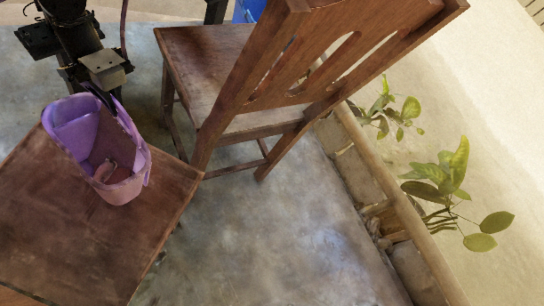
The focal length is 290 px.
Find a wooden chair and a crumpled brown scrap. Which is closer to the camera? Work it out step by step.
Wooden chair: at (260, 101), depth ≈ 73.3 cm
Crumpled brown scrap: at (107, 164), depth ≈ 62.3 cm
Compare the depths: 62.3 < 73.3
Answer: crumpled brown scrap
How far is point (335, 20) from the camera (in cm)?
47.5
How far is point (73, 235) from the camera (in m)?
0.659
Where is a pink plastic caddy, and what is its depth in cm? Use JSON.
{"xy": [71, 117], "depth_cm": 60.5}
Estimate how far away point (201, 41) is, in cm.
98.4
